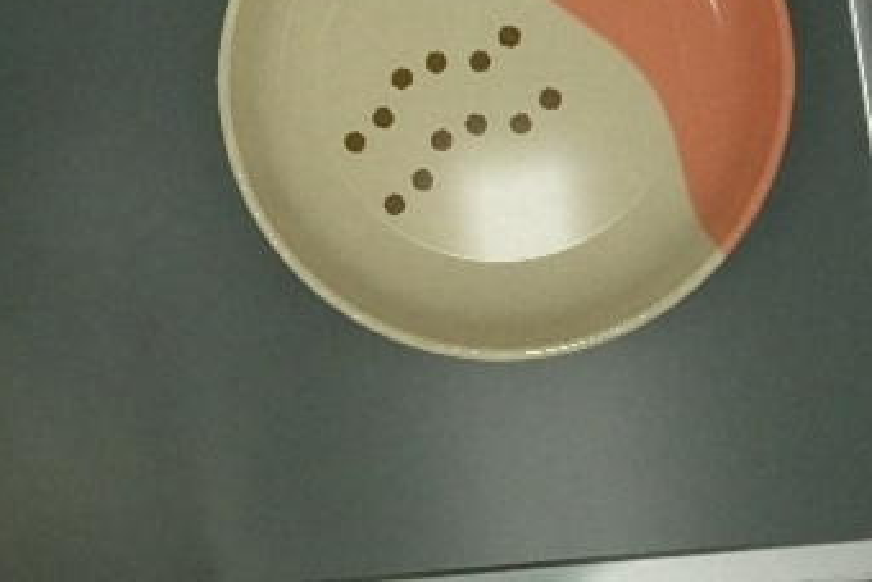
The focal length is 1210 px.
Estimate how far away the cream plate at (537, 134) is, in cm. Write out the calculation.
Actual span ≈ 16.0 cm
Opposite edges: (218, 75), (795, 75)
Apparent span = 795 - 218 = 577 px
Depth = focal length · actual span / apparent span = 1210 · 16.0 / 577 = 33.6 cm
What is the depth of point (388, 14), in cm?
36.1
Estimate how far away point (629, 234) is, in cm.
34.7
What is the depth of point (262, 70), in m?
0.361
